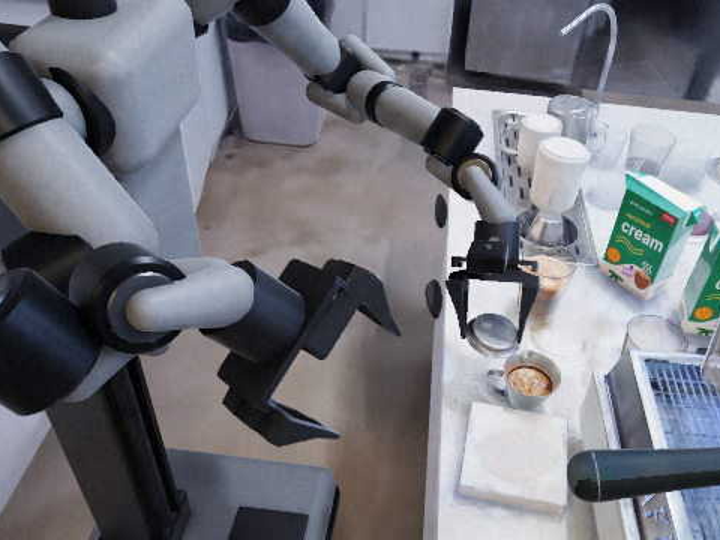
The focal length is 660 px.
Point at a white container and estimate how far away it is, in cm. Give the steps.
Position in the image: (530, 143)
Edges: (515, 154), (546, 114)
Size in the image = sqrt((546 - 515)**2 + (154 - 114)**2) = 51 px
Physical size ~ 9.5 cm
Depth = focal length * physical size / size in the image = 660 * 9.5 / 51 = 122.9 cm
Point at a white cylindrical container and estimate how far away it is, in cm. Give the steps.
Position in the image: (570, 159)
Edges: (534, 170), (582, 178)
Size in the image = sqrt((582 - 534)**2 + (178 - 170)**2) = 49 px
Physical size ~ 8.5 cm
Depth = focal length * physical size / size in the image = 660 * 8.5 / 49 = 114.5 cm
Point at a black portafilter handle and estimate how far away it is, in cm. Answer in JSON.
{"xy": [683, 468], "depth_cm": 45.0}
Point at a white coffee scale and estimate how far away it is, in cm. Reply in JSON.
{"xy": [531, 450], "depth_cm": 77.7}
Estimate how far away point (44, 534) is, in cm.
153.2
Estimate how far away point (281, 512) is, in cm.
140.4
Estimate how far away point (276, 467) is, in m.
1.49
